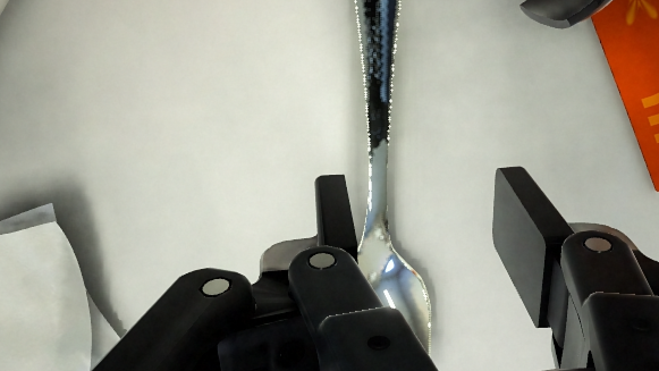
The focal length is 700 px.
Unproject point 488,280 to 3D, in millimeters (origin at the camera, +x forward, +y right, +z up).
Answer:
(250, 56, -34)

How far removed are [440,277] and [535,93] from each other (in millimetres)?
72

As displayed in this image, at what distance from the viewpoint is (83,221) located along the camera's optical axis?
231 mm

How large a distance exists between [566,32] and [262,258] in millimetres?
130

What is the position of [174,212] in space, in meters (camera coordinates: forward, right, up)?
(0.231, -0.050, -0.009)

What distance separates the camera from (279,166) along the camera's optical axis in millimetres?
227

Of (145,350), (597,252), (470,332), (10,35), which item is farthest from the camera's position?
(470,332)

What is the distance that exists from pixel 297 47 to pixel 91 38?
0.197 feet

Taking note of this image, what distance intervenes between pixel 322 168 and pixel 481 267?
6.8 centimetres

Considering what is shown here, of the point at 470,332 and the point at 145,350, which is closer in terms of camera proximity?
the point at 145,350

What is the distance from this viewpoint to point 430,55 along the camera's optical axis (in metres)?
0.214

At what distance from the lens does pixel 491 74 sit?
0.218 m

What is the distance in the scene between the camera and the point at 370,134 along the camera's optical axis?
215 mm

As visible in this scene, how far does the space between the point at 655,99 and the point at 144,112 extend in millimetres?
160

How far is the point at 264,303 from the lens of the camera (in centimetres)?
12.3

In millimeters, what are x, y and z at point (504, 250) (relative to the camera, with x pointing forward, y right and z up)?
(167, 42, -15)

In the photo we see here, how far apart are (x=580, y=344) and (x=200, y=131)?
14.0cm

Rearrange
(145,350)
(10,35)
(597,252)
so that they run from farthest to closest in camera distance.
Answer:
(10,35)
(597,252)
(145,350)

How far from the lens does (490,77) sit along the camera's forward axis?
0.218 meters

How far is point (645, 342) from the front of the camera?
0.311 ft

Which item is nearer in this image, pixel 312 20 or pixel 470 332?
pixel 312 20

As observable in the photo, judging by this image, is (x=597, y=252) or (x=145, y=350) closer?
(x=145, y=350)

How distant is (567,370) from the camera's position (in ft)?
0.338
